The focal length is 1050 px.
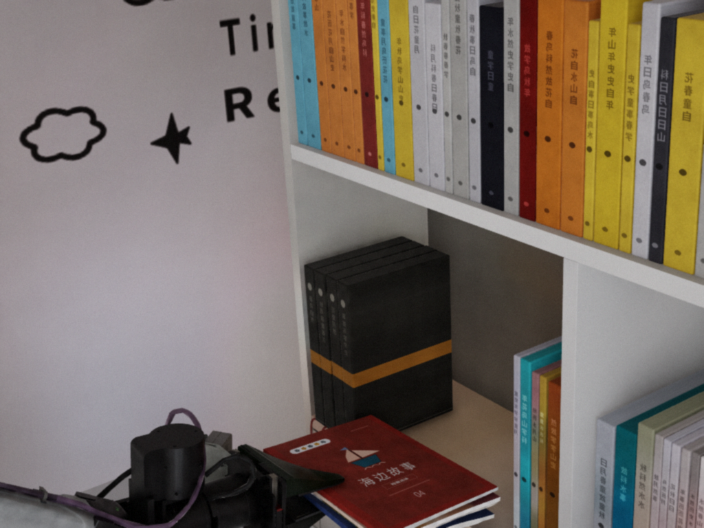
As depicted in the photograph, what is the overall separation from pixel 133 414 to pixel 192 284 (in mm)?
359

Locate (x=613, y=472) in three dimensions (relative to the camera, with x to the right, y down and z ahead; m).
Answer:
(0.252, 0.201, 1.010)

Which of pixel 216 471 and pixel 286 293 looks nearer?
pixel 216 471

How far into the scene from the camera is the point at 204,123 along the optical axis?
8.243 feet

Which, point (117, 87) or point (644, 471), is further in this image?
point (117, 87)

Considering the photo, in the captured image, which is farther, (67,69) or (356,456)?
(67,69)

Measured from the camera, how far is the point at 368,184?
3.892ft

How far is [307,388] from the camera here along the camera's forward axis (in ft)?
4.713

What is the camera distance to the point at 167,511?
1.072 m

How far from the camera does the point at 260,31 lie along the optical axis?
8.310 feet

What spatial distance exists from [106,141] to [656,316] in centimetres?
163.5

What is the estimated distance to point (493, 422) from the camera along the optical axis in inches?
55.26

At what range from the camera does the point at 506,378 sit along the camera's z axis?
4.654ft

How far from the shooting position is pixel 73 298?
2.439m

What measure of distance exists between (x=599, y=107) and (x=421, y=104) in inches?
9.63

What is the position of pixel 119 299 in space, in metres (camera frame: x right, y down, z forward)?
(-0.557, 0.085, 2.508)

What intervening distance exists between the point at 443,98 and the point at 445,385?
0.492 metres
